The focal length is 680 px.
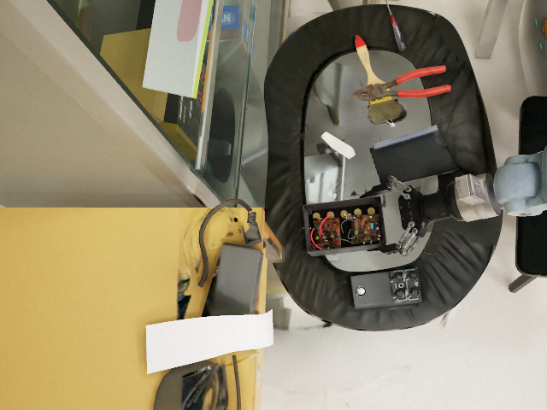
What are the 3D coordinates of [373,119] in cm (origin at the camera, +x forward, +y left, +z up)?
(134.6, -20.0, 17.1)

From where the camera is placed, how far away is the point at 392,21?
54.79 inches

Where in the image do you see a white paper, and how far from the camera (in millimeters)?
(185,349), 966 millimeters

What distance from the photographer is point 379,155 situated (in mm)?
1324

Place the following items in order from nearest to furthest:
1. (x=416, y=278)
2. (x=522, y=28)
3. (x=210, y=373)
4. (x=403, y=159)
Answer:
(x=210, y=373)
(x=416, y=278)
(x=403, y=159)
(x=522, y=28)

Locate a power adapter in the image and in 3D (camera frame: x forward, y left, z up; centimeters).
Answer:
(228,288), at (97.4, 6.5, -12.0)

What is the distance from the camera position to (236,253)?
98.6 centimetres

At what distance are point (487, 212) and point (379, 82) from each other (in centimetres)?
37.9

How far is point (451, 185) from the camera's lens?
1.15m

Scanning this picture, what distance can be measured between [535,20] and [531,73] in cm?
13.1

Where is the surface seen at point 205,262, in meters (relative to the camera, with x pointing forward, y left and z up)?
(0.999, 0.100, -0.085)

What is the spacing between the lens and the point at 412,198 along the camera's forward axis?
1206 mm

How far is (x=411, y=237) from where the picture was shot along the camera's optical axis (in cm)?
118.7

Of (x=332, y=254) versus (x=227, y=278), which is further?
(x=332, y=254)

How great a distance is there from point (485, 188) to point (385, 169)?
0.25m

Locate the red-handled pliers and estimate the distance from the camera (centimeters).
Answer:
[376,92], 134.1 centimeters

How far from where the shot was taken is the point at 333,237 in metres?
1.28

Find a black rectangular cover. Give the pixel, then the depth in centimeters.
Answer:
(431, 157), 130.7 centimeters

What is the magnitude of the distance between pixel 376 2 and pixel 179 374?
1063 mm

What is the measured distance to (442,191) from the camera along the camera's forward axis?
3.850 ft

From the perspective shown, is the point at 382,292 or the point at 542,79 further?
the point at 542,79
